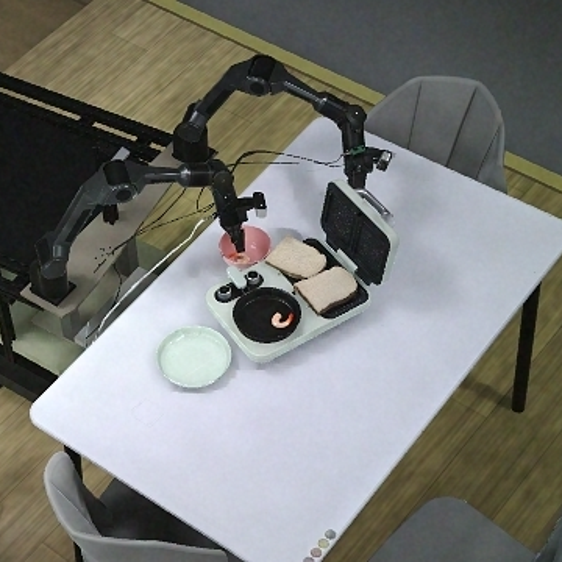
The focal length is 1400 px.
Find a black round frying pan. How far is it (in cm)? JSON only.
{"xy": [261, 314], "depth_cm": 338.7}
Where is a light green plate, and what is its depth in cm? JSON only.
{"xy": [208, 350], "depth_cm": 338.9}
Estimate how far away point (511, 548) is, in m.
3.288
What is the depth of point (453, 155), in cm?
381.4
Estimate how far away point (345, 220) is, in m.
3.416
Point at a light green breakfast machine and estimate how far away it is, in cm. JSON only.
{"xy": [375, 259], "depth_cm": 335.6}
